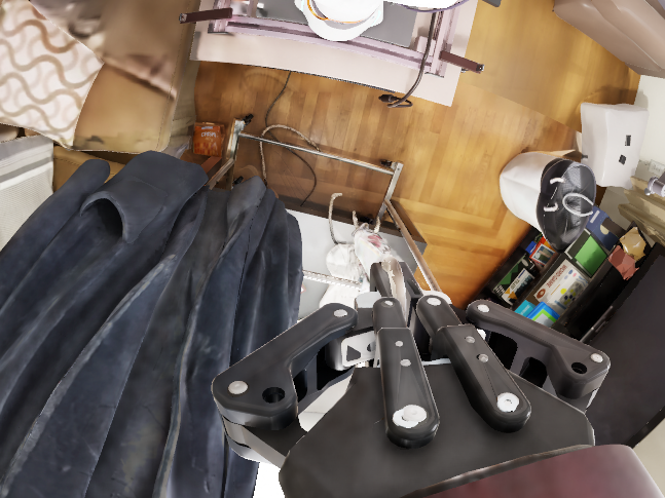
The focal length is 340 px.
Query: Give me the depth of the crisps located at (208, 140). [cm]
Result: 139.5
Query: The patterned cushion located at (46, 62) is how far from the crisps located at (208, 140)? [cm]
Result: 79.6
Query: What distance separates the metal clothes rack located at (395, 175) from the camera? [cm]
Result: 144.7
